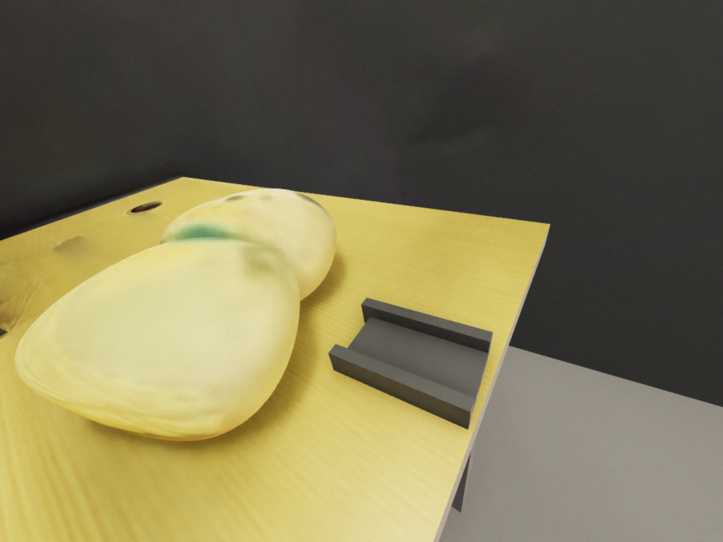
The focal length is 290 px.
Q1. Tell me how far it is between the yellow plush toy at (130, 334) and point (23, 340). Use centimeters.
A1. Estimated: 7 centimeters.

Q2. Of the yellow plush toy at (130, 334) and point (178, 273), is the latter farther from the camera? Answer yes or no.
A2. Yes.

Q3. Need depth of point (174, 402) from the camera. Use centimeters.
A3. About 12 centimeters from the camera.

